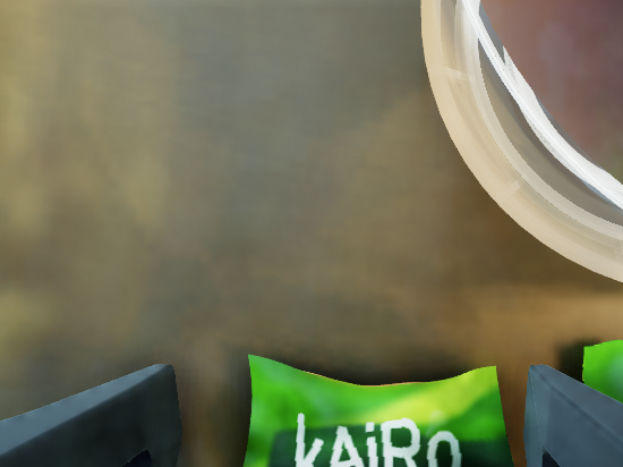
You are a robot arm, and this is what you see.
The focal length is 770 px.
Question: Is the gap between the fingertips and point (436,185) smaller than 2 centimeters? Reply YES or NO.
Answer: NO.

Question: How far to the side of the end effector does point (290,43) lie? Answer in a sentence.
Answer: For the fingers to line up with point (290,43), the hand should shift 1.2 centimeters left.

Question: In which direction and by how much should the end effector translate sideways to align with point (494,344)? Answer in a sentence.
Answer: To be in line with point (494,344), the fingertips should slide 2.4 centimeters right.

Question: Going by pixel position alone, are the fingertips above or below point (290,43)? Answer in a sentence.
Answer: In the picture, the fingertips are below point (290,43).

